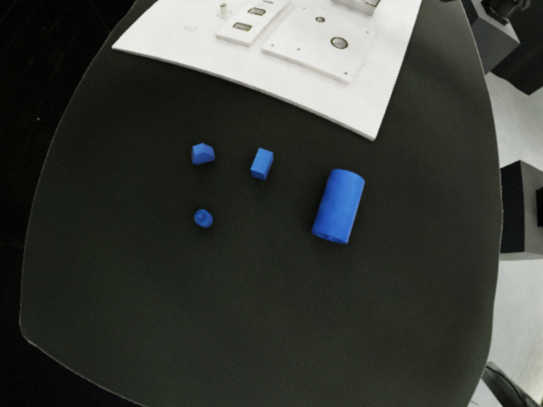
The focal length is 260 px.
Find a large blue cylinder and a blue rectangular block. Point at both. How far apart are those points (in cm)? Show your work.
Large blue cylinder: at (335, 216), depth: about 20.7 cm
Blue rectangular block: at (261, 169), depth: about 21.3 cm
Difference in the image plane: about 7.3 cm
Depth difference = 21.3 - 20.7 = 0.6 cm
Straight-line distance = sqrt(difference in the image plane^2 + depth difference^2) = sqrt(7.3^2 + 0.6^2) = 7.3 cm
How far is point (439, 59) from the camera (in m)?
0.301
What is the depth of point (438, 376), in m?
0.224
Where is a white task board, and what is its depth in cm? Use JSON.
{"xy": [355, 53], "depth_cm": 26.2}
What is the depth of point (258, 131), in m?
0.246
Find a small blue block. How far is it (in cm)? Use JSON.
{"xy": [202, 154], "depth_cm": 21.2}
